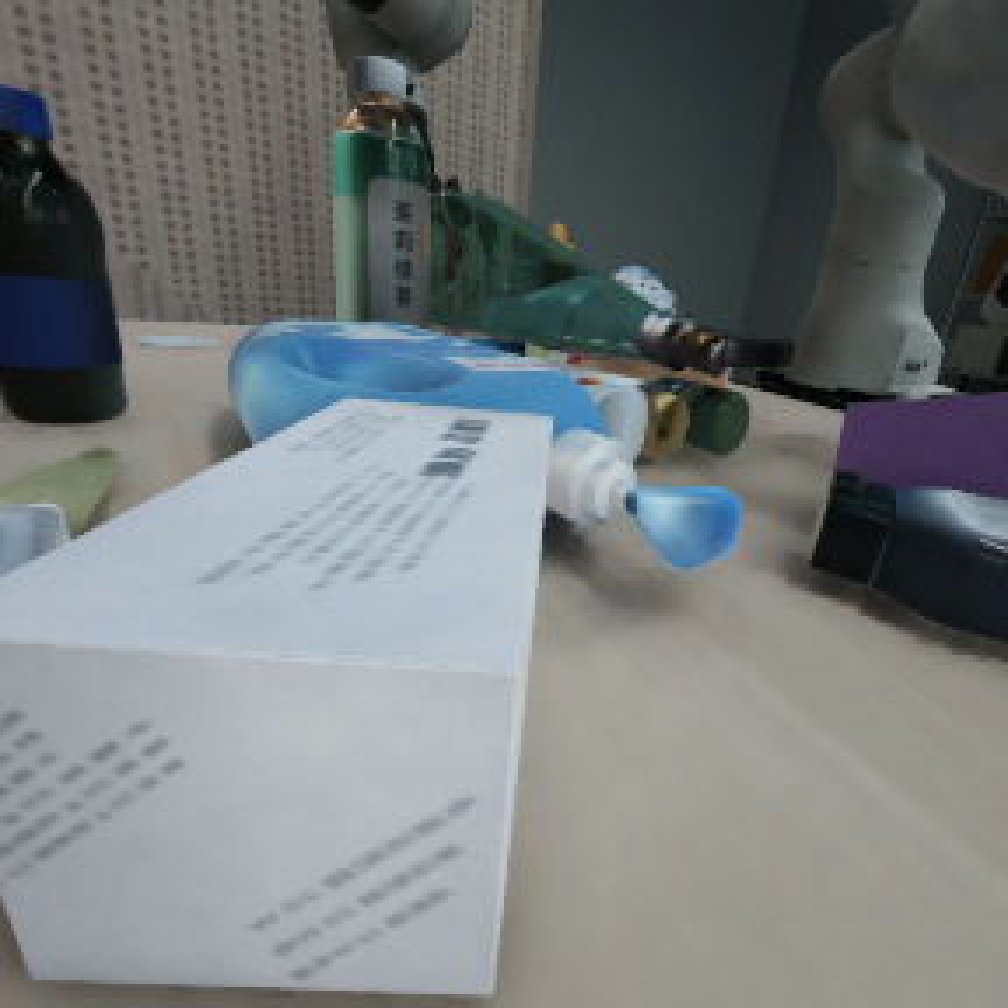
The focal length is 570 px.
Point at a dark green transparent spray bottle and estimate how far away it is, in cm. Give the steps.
Pixel: (502, 288)
Opposite edges: (528, 342), (547, 231)
Size in the image = √((547 − 528)² + (342 − 231)²) = 113 px
Real size ≈ 7.8 cm
Depth = focal length × real size / size in the image = 570 × 7.8 / 113 = 39.3 cm
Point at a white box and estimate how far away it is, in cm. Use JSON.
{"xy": [232, 740], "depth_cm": 6.4}
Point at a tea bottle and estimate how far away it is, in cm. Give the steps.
Pixel: (390, 155)
Opposite edges: (333, 210), (430, 210)
Size in the image = 430 − 333 = 97 px
Real size ≈ 6.0 cm
Depth = focal length × real size / size in the image = 570 × 6.0 / 97 = 35.3 cm
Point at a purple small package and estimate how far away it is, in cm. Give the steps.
Pixel: (936, 453)
Opposite edges: (955, 489), (968, 396)
Size in the image = √((968 − 955)² + (489 − 396)²) = 94 px
Real size ≈ 3.6 cm
Depth = focal length × real size / size in the image = 570 × 3.6 / 94 = 21.8 cm
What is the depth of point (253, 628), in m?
0.063
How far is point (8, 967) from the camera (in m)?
0.080
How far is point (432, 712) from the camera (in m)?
0.063
